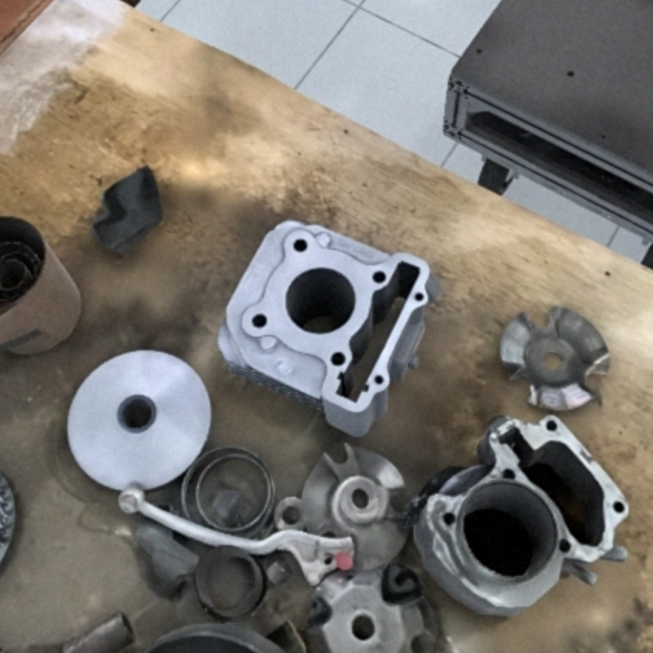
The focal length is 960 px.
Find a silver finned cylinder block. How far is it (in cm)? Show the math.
Pixel: (314, 278)
Edges: (244, 273), (418, 363)
Size in the image = sqrt((418 - 244)**2 + (363 - 273)**2) = 196 px
Real size ~ 14.3 cm
Depth = focal length * real size / size in the image = 960 * 14.3 / 196 = 70.0 cm
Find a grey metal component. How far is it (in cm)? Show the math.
Pixel: (156, 541)
Edges: (139, 522), (185, 574)
Size in the image = sqrt((185 - 139)**2 + (574 - 522)**2) = 69 px
Real size ~ 5.1 cm
Depth = focal length * real size / size in the image = 960 * 5.1 / 69 = 71.0 cm
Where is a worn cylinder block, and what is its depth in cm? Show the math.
Pixel: (514, 548)
Edges: (443, 588), (594, 460)
Size in the image = sqrt((594 - 443)**2 + (588 - 460)**2) = 198 px
Real size ~ 13.5 cm
Depth = focal length * real size / size in the image = 960 * 13.5 / 198 = 65.5 cm
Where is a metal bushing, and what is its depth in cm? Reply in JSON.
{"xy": [94, 644], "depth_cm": 65.5}
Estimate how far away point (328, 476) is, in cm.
71.3
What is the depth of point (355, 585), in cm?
67.8
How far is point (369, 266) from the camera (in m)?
0.70
